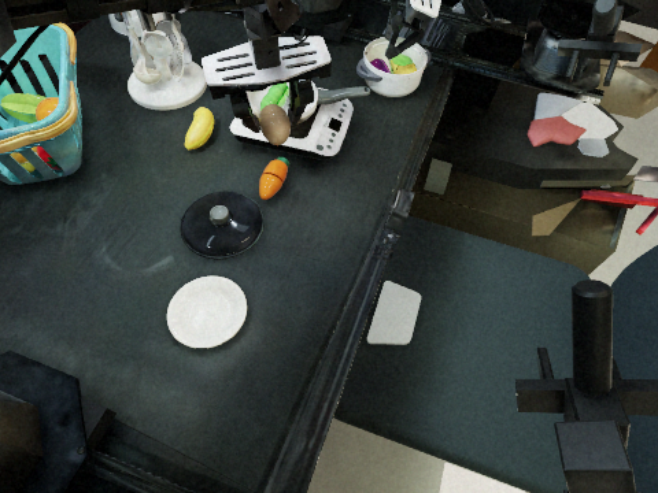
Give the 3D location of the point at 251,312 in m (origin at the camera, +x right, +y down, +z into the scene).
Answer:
(-0.101, 0.088, 0.567)

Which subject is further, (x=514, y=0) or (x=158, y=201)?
(x=514, y=0)

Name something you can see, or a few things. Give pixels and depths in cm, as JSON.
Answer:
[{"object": "flat white quadrilateral", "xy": [403, 317], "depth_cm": 80.0}, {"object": "blue basket", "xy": [15, 138], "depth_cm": 55.3}, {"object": "egg", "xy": [273, 117], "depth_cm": 59.2}, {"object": "yellow banana", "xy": [200, 132], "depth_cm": 70.3}, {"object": "dark pot lid", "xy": [222, 236], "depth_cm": 61.2}, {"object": "white plate", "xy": [215, 323], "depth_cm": 55.4}]

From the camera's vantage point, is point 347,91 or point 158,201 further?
point 347,91

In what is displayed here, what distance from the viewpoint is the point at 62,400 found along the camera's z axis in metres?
0.462

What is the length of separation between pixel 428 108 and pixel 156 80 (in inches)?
19.16

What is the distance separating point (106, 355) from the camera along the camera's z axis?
20.97 inches

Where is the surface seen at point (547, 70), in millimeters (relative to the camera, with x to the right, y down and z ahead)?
(425, -342, 819)

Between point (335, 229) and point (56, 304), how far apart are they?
1.262ft

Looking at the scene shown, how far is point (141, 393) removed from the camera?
50.9 centimetres

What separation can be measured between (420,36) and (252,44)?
34.3 cm

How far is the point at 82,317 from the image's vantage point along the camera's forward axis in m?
0.558

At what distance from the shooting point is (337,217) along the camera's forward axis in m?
0.655

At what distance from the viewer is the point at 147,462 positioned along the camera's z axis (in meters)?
0.472

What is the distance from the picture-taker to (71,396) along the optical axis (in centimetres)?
46.4

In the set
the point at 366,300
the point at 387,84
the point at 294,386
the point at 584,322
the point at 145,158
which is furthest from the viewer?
the point at 387,84

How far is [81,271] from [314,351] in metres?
0.338

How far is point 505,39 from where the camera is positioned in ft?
3.288
